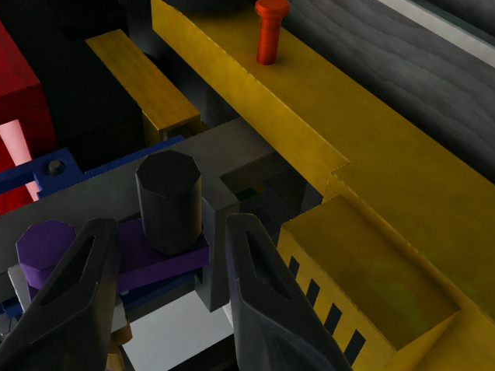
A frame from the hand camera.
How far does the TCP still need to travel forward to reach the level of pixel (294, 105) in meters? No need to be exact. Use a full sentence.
Along the gripper's pointing direction, pixel (294, 105) lies ahead of the fingertips by 0.03 meters.

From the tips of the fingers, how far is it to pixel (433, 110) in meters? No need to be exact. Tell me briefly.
Straight-line range from the fingertips to pixel (433, 110): 0.07 meters.

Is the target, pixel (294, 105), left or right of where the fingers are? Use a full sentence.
For alignment with pixel (294, 105), the direction of travel is right.

